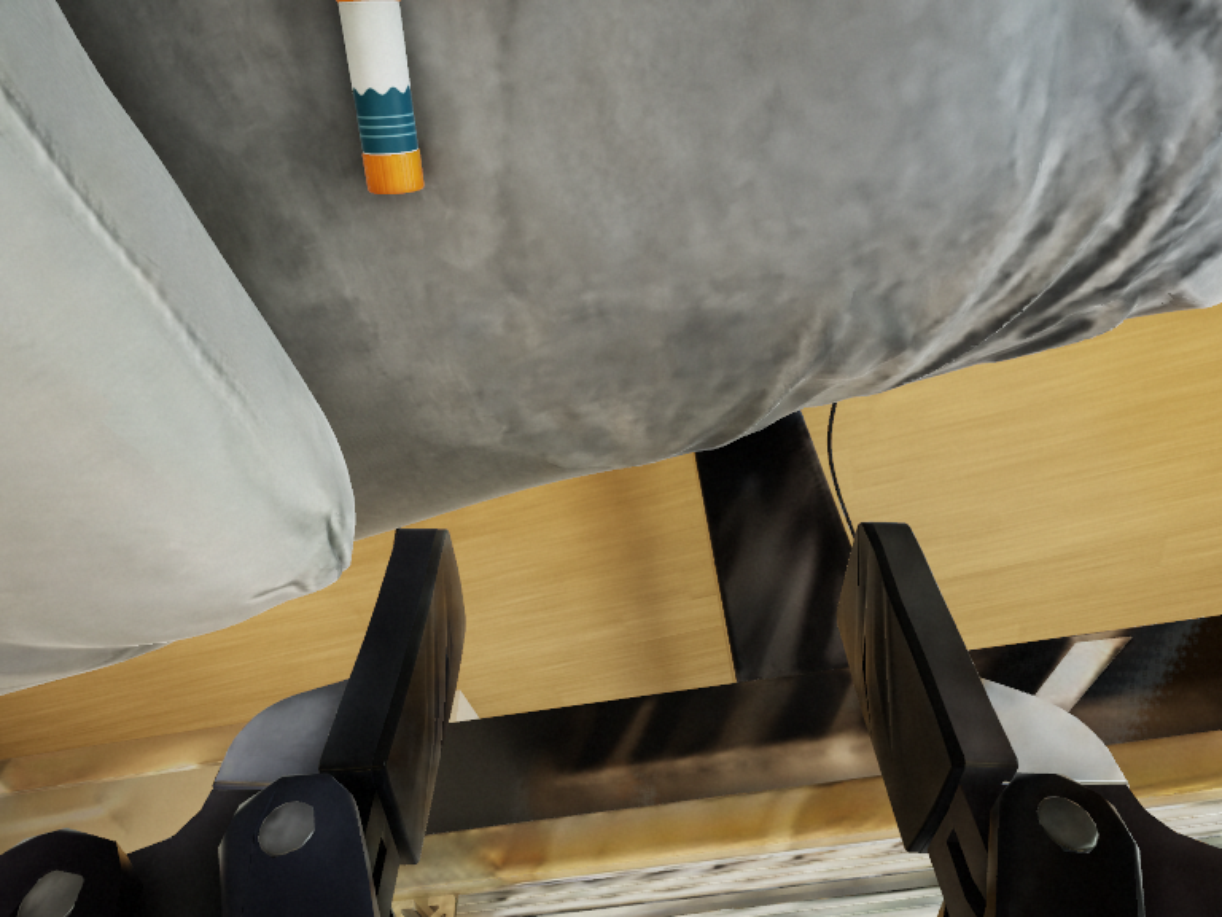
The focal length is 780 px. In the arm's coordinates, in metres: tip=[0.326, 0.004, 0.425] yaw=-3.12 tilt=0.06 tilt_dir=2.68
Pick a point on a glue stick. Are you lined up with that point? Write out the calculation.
Glue stick: at (377, 88)
Spot straight below the gripper: (589, 49)
Gap right in the picture ≈ -0.095 m
Gap up in the picture ≈ -0.007 m
Picture right, in the arm's axes = (cos(yaw), sin(yaw)) = (cos(-3.12), sin(-3.12)) = (-1.000, -0.022)
Picture up, in the arm's axes = (-sin(yaw), cos(yaw)) = (0.022, -1.000)
Move = gap right × picture right + gap up × picture up = -0.095 × (-1.000, -0.022) + (-0.007) × (0.022, -1.000) = (0.095, 0.009) m
Target = tip + move = (0.326, 0.004) + (0.095, 0.009) = (0.421, 0.013) m
Distance to move = √(0.095² + 0.009²) = 0.095 m
Lined up (within 0.02 m)? 0.095 ≥ 0.02, so no
